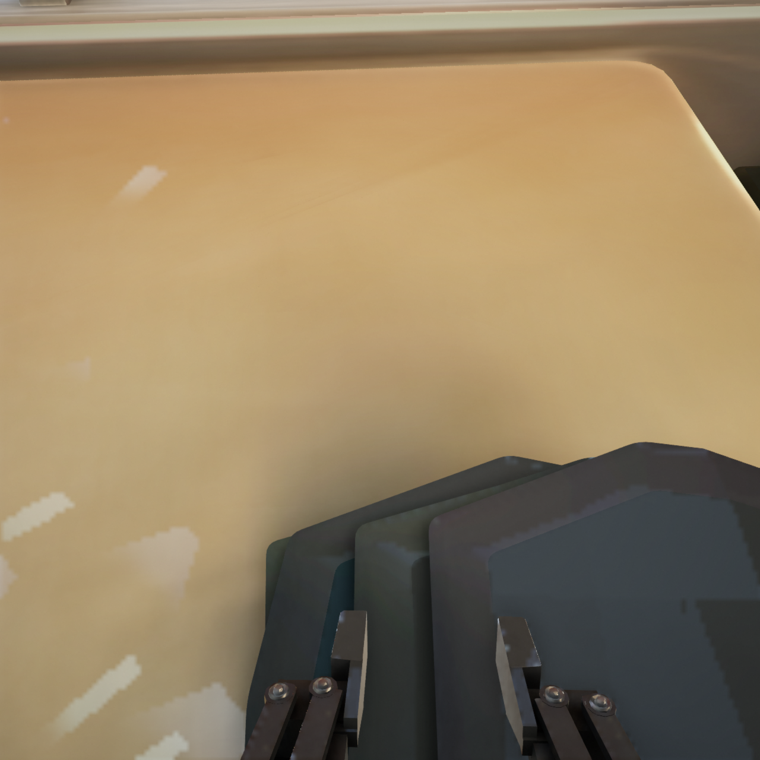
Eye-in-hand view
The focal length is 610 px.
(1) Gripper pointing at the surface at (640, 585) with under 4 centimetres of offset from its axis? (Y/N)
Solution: N
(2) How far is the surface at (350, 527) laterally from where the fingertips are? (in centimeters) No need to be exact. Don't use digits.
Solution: left by three centimetres
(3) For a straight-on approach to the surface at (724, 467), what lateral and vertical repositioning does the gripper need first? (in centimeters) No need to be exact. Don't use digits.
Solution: right by twelve centimetres / up by two centimetres
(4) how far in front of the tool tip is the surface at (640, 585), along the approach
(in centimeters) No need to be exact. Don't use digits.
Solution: four centimetres
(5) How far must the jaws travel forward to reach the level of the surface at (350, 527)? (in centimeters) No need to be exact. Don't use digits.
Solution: eight centimetres
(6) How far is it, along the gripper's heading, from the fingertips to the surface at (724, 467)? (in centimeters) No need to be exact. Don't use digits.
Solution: eight centimetres
